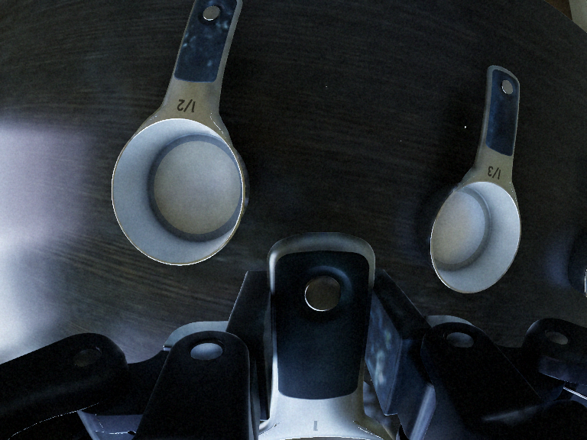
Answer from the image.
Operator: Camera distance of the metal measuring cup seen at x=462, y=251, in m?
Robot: About 0.168 m
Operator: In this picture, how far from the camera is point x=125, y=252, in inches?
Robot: About 6.8 in
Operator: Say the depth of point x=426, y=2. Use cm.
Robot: About 14.3 cm
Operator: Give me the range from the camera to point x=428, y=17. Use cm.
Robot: About 14.5 cm
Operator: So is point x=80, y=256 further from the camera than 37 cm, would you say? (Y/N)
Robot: N
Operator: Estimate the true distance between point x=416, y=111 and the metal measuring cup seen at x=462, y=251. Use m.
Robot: About 0.093 m
